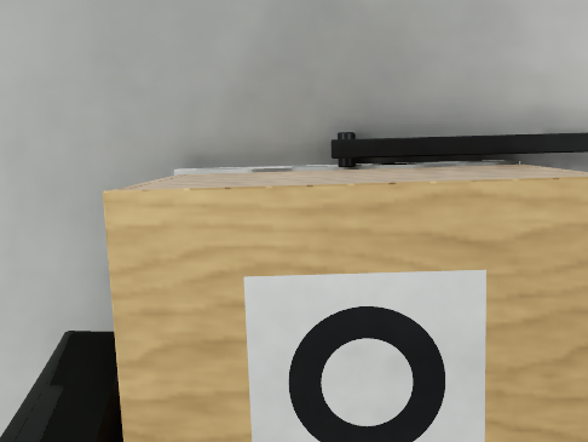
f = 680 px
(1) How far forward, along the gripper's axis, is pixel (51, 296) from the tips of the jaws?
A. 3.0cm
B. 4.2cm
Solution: A.
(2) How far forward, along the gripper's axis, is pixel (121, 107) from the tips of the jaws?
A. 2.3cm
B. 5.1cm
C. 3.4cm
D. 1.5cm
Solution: B.
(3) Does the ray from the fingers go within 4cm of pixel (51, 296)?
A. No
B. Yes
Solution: A.
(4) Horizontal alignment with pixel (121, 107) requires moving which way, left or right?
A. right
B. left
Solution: B.
